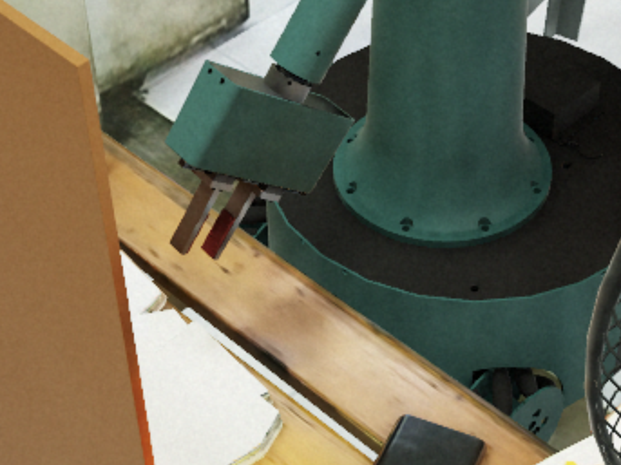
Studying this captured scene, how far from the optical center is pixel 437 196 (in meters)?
1.634

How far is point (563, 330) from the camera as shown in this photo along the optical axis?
164.3 cm

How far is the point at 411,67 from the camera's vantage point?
1539mm

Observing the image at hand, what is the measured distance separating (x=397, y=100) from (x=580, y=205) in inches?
10.25

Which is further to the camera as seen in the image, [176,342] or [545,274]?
[545,274]

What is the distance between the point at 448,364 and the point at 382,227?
0.552 feet

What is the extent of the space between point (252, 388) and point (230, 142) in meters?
0.220

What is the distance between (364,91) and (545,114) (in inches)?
9.03

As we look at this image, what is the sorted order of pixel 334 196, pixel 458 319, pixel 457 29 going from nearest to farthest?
pixel 457 29, pixel 458 319, pixel 334 196

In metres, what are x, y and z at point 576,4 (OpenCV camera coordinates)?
(0.409, -0.350, 2.311)

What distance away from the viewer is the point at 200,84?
115.7cm

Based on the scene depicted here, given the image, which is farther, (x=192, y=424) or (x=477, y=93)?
(x=477, y=93)

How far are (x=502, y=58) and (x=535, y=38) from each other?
1.270ft

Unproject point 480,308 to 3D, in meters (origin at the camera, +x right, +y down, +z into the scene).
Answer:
(0.180, 0.080, 1.589)

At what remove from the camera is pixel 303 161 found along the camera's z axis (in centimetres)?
123.6

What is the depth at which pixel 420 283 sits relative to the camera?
5.265 feet

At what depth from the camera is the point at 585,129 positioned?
1.779 m

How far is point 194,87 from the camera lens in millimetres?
1161

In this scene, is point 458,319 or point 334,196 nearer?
point 458,319

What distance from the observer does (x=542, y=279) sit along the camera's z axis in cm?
160.4

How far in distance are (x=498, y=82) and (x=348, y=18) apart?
16.47 inches

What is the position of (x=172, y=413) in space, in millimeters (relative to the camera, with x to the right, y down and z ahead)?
(-114, 150, 1239)

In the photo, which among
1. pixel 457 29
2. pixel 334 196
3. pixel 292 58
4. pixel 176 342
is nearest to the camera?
pixel 292 58
